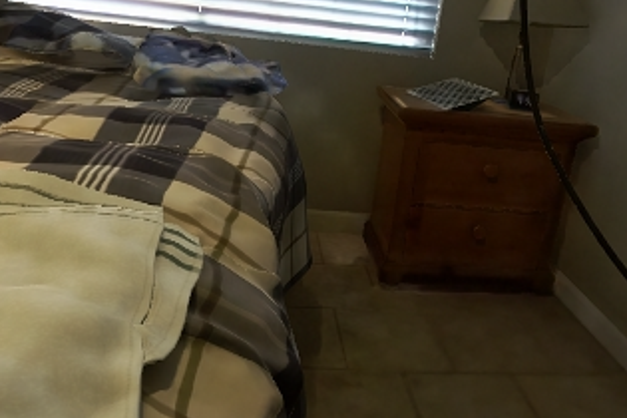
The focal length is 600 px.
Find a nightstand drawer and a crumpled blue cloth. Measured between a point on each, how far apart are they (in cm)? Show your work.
Nightstand drawer: at (456, 176), depth ≈ 194.7 cm
Crumpled blue cloth: at (223, 68), depth ≈ 136.2 cm
Gap in the image plane ≈ 68.1 cm
Depth gap = 194.7 - 136.2 = 58.5 cm
Total distance = √(gap in the image plane² + depth gap²) = √(68.1² + 58.5²) = 89.8 cm
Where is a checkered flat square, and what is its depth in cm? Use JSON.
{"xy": [456, 90], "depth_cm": 202.8}
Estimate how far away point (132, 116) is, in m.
0.983
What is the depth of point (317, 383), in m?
1.493
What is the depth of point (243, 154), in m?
0.961
